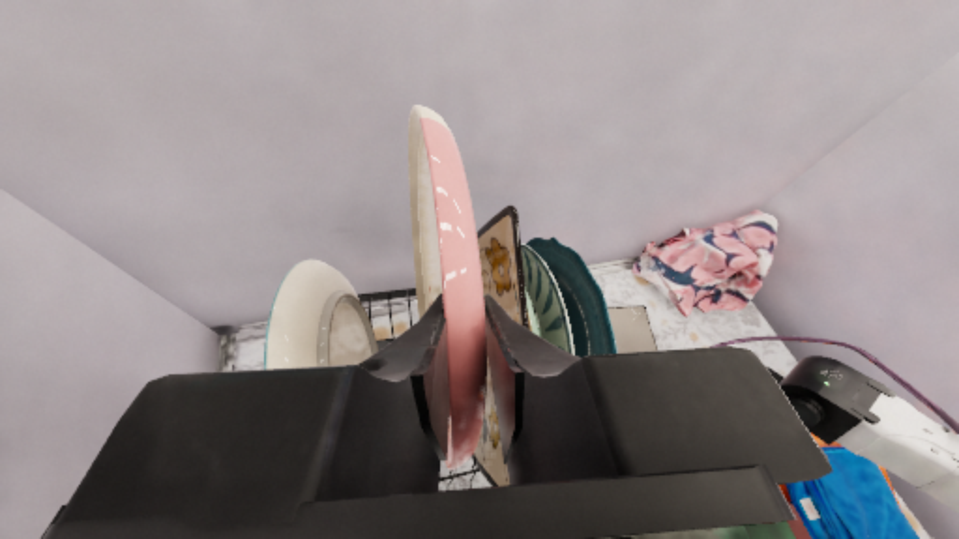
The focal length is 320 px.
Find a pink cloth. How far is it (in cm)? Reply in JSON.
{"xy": [705, 270], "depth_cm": 71.7}
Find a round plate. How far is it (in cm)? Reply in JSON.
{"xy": [454, 279], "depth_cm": 11.1}
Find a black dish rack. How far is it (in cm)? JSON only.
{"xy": [377, 294], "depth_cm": 39.1}
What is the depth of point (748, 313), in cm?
76.7
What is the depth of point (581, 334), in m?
0.291
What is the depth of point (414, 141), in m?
0.222
